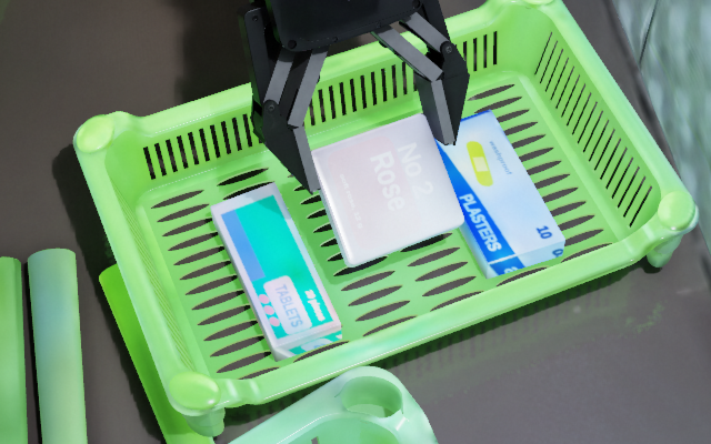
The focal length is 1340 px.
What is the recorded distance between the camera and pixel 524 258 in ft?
2.495

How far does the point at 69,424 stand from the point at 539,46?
36.0cm

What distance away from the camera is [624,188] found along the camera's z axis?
2.536 ft

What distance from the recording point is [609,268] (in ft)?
2.374

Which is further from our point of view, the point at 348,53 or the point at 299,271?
the point at 348,53

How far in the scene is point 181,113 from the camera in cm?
78.0

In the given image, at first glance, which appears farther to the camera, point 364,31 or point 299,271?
point 299,271

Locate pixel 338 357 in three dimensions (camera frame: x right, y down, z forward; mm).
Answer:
(-9, 70, 695)

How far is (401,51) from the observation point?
70.6 centimetres

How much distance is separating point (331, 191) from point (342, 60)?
0.110 meters

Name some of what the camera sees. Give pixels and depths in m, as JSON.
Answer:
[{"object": "pale pink square box", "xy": [380, 202], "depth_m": 0.730}, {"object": "green basket", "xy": [123, 203], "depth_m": 0.758}, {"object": "green tube", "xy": [48, 271], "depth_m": 0.752}]

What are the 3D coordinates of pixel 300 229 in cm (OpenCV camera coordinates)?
(-3.2, 0.4, 78.6)

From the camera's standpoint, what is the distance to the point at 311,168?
711 mm

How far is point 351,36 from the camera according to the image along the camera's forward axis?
26.80 inches

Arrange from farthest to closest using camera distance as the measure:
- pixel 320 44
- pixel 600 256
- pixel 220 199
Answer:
pixel 220 199 > pixel 600 256 > pixel 320 44

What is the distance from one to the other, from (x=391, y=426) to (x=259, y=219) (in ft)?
0.963

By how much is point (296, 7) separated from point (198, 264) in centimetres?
18.0

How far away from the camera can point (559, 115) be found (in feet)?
2.697
